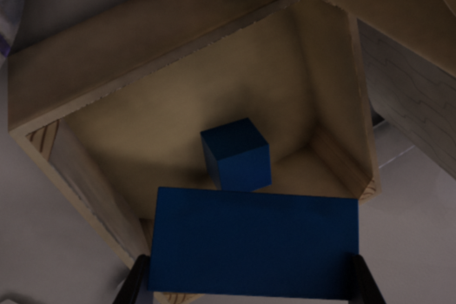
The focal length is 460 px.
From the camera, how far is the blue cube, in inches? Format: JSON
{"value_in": 9.1}
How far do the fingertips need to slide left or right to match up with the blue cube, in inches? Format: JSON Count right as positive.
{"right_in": -0.4}
